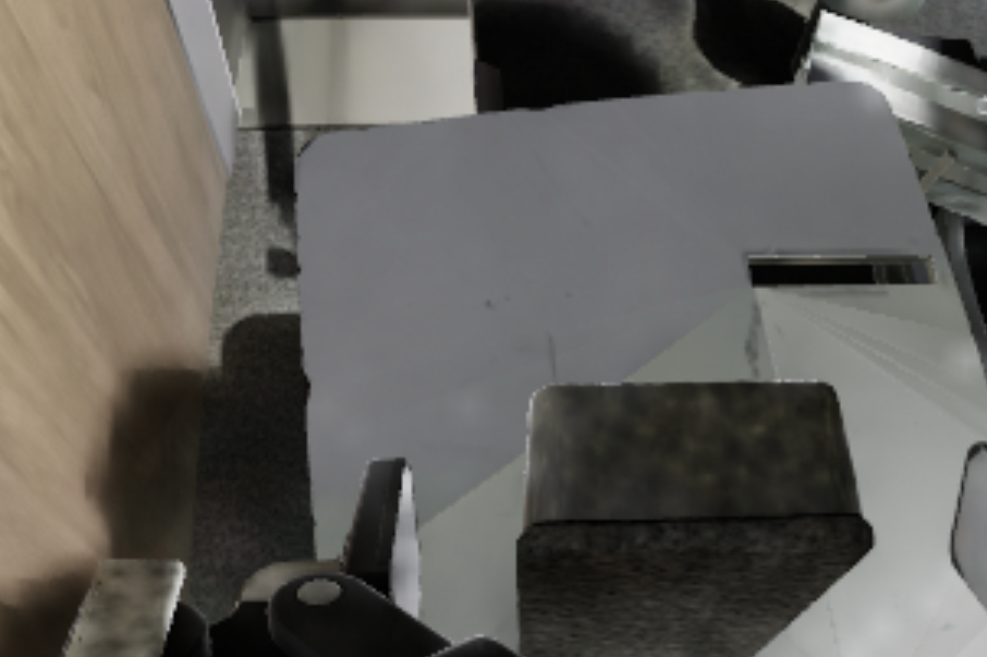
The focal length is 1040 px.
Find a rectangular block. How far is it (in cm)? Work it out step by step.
Pixel: (736, 524)
Opposite edges: (519, 535), (871, 529)
Span in pixels = sqrt((871 - 519)^2 + (535 - 529)^2) = 352 px
True span ≈ 5.2 cm
Distance = focal length * true span / span in pixels = 1040 * 5.2 / 352 = 15.4 cm
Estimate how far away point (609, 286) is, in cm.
30.5
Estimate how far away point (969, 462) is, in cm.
15.5
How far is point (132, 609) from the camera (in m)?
0.096
